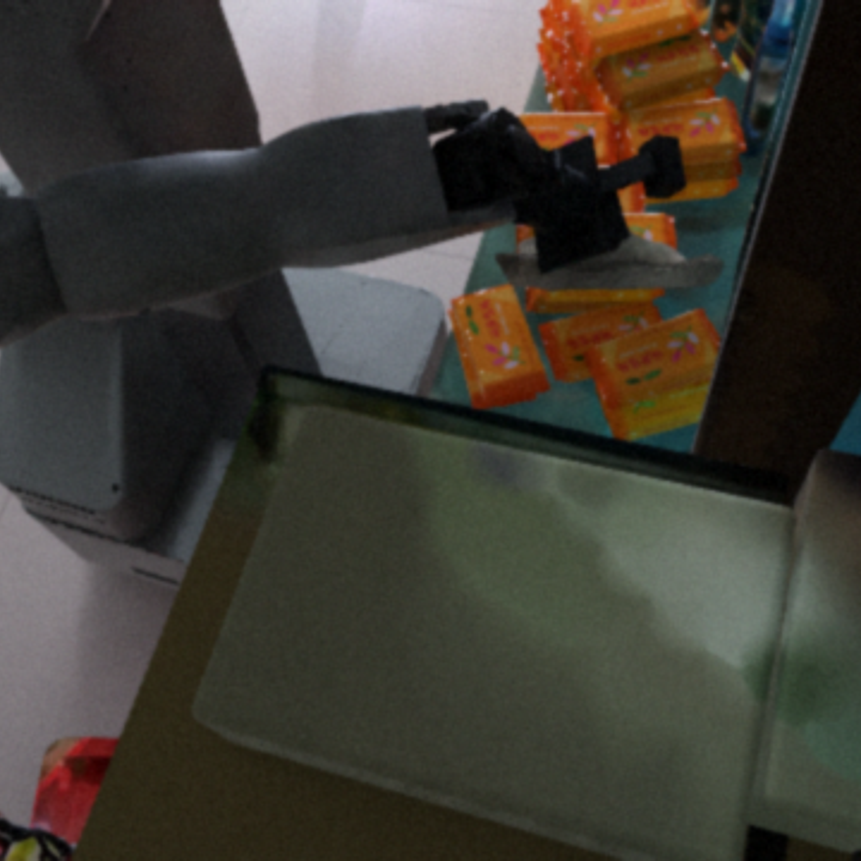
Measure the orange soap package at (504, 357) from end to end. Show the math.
Real size ~ 12.1 cm
Endpoints: (482, 289), (518, 399)
Size in pixels = sqrt((518 - 482)**2 + (399 - 289)**2) = 116 px
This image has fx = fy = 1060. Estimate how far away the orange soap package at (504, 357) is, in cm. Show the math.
Distance = focal length * real size / size in pixels = 1060 * 12.1 / 116 = 110.6 cm
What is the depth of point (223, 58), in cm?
96.5
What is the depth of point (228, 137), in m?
1.011
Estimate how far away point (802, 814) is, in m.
0.553
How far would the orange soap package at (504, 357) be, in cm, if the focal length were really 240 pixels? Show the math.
Distance = focal length * real size / size in pixels = 240 * 12.1 / 116 = 25.0 cm
